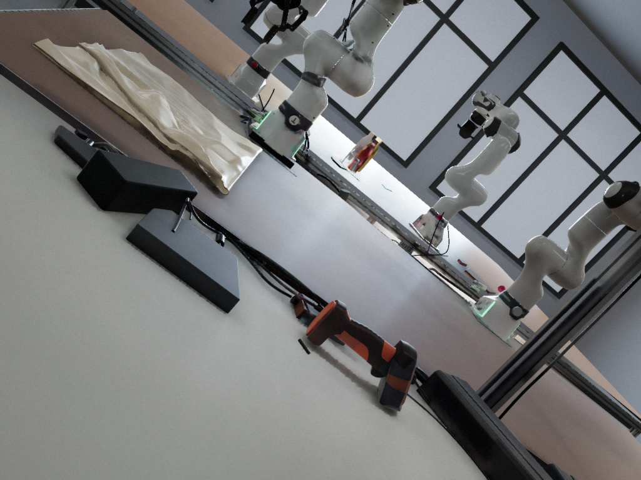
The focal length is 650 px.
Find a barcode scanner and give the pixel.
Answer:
(333, 315)

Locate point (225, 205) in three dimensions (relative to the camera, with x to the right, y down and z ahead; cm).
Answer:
(-18.4, -6.6, 126.1)

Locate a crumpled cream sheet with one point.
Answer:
[213,140]

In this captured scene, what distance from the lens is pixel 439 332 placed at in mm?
1714

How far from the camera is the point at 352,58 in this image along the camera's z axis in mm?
1991

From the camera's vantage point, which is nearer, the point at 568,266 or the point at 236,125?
the point at 236,125

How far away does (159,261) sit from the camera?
2.834ft

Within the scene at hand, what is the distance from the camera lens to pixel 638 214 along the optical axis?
217.8 cm

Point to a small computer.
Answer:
(201,262)

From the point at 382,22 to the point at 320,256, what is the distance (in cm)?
86.5

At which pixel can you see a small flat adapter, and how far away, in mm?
(64,137), 947 mm

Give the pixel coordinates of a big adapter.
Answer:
[128,177]

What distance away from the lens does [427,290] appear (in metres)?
2.109

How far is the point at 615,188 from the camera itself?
218.2 centimetres

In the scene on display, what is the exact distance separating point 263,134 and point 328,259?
0.704 meters

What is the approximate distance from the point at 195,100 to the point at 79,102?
0.769 metres

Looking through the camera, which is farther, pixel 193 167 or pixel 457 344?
pixel 457 344

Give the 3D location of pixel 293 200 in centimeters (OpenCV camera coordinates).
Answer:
(-7.3, -10.5, 175.5)

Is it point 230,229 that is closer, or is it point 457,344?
point 230,229

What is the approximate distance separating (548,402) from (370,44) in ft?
4.052

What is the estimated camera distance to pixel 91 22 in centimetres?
177.6

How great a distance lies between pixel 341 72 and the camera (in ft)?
6.569
